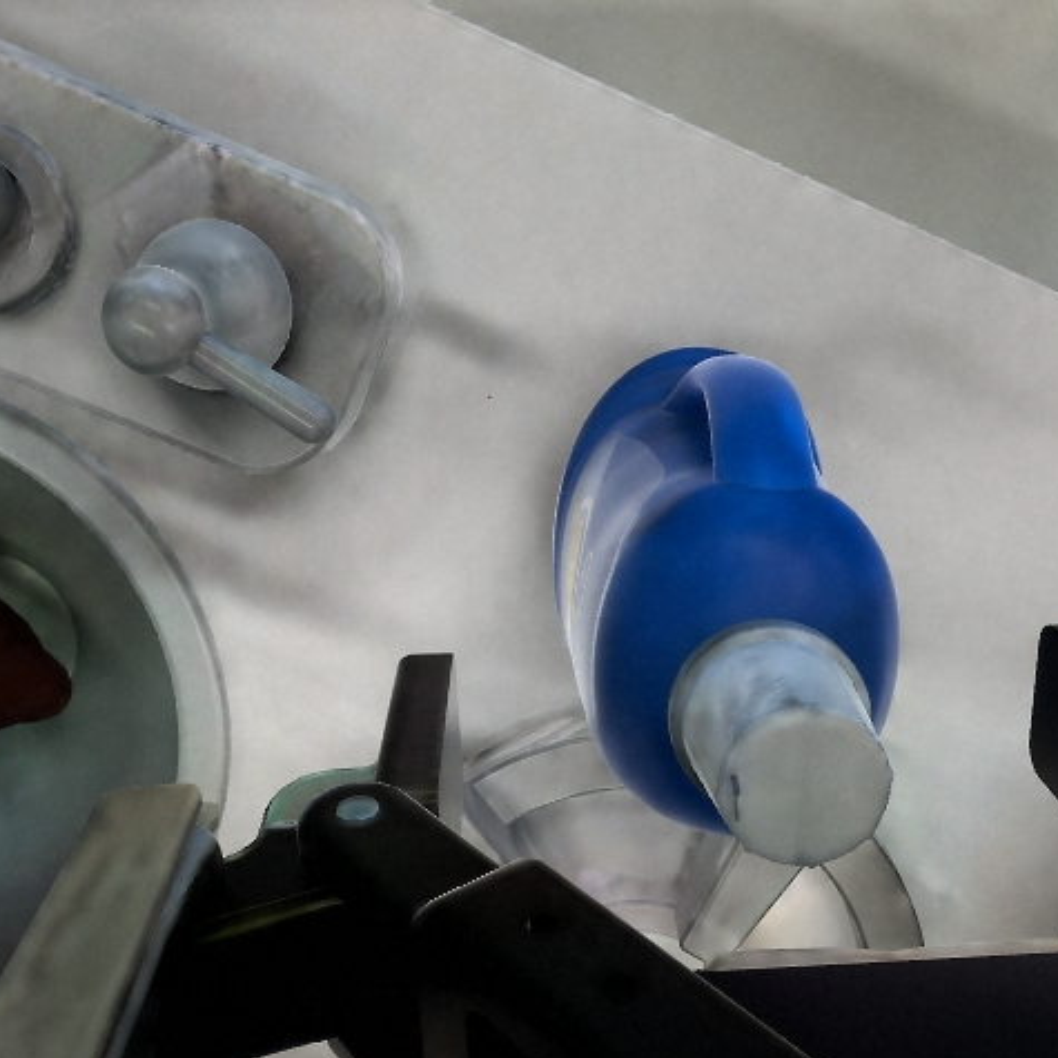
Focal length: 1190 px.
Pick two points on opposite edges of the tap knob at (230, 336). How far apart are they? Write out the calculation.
Actual size ~ 2.8 cm
Opposite edges: (209, 389), (267, 247)
Apparent size = sqrt((267 - 209)**2 + (389 - 247)**2) = 153 px
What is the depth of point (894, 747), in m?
0.262
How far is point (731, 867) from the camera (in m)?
0.242
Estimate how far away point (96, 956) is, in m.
0.090
